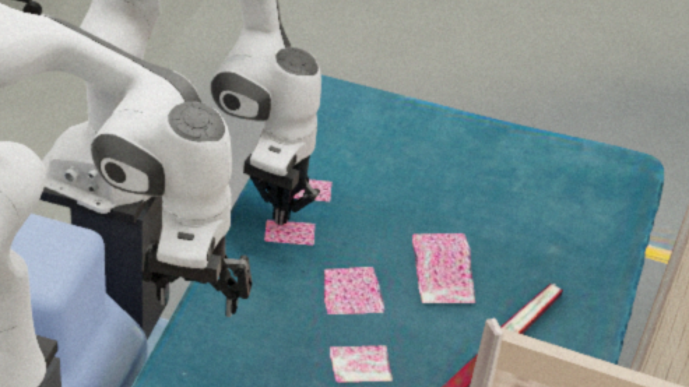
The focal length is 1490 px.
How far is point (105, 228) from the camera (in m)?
2.696
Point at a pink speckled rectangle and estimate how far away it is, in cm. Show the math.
Location: (440, 243)
Edges: (413, 250), (469, 247)
Size in the image = sqrt((469 - 413)**2 + (250 - 247)**2) = 56 px
Real size ~ 9.8 cm
Distance = focal length * real size / size in the image = 1490 * 9.8 / 56 = 260.8 cm
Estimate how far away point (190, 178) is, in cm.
183.1
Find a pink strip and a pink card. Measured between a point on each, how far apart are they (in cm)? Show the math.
Pink strip: at (362, 281), depth ~ 253.7 cm
Pink card: at (287, 229), depth ~ 263.1 cm
Difference in the image plane ~ 15.2 cm
Depth difference = 263.1 - 253.7 = 9.4 cm
Straight-line distance = sqrt(difference in the image plane**2 + depth difference**2) = sqrt(15.2**2 + 9.4**2) = 17.9 cm
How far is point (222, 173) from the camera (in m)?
1.844
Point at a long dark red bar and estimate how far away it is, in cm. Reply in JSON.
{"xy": [523, 315], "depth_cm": 246.6}
